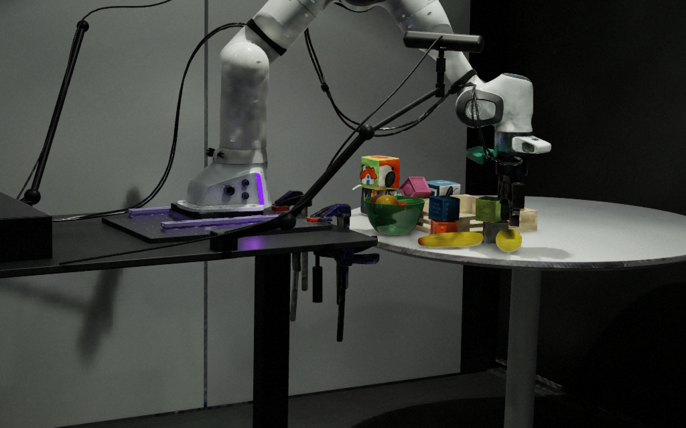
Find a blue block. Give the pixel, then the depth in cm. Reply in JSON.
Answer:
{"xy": [440, 212], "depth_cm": 340.5}

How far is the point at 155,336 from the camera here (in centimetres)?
432.1

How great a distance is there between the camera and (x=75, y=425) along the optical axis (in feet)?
13.889

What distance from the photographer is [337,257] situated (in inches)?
131.01

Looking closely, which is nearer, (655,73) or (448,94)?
(448,94)

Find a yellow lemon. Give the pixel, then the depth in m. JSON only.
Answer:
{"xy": [503, 238], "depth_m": 3.306}

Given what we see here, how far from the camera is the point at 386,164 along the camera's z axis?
146.36 inches

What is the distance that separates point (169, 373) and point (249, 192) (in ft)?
4.151

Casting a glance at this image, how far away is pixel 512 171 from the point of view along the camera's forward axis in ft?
10.703

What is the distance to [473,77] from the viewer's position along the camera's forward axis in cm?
335.9

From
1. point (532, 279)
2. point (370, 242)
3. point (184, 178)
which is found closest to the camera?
point (370, 242)

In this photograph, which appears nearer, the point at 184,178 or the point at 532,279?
the point at 532,279

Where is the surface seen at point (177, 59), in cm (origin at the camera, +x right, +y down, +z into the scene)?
(-49.6, -46.6, 421.5)

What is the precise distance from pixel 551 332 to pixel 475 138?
0.714 metres

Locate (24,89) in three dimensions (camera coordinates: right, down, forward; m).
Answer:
(-0.906, -0.356, 3.991)

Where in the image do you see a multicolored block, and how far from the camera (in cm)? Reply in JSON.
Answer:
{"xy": [382, 171], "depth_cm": 371.3}

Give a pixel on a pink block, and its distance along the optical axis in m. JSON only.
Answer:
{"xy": [423, 190], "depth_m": 3.753}

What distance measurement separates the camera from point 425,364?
485.9 centimetres

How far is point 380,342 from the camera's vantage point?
15.588ft

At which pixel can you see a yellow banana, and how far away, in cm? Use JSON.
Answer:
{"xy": [449, 239], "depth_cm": 334.8}

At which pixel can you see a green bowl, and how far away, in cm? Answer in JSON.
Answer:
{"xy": [394, 219], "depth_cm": 346.7}

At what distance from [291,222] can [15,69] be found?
4.925ft

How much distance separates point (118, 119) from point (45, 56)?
0.949ft
